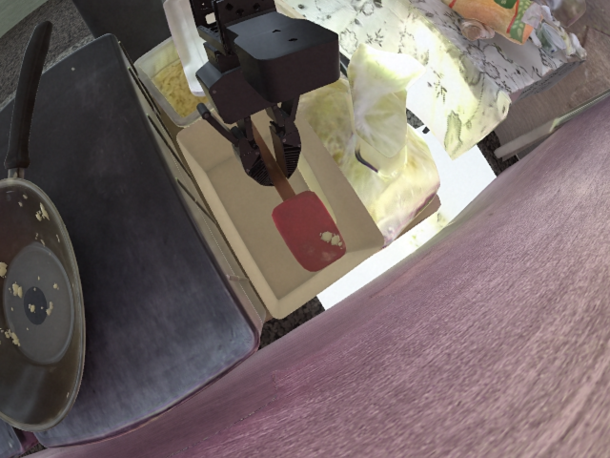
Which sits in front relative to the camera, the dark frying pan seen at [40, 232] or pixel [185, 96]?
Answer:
the dark frying pan seen at [40, 232]
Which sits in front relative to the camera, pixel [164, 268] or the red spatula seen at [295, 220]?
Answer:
pixel [164, 268]
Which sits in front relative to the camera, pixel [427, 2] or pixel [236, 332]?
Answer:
pixel [236, 332]
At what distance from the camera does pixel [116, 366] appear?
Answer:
around 22.3 cm
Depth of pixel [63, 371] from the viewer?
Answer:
around 19.7 cm
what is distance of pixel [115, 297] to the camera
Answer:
around 23.6 cm
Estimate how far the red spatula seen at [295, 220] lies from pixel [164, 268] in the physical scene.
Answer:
around 15.3 cm
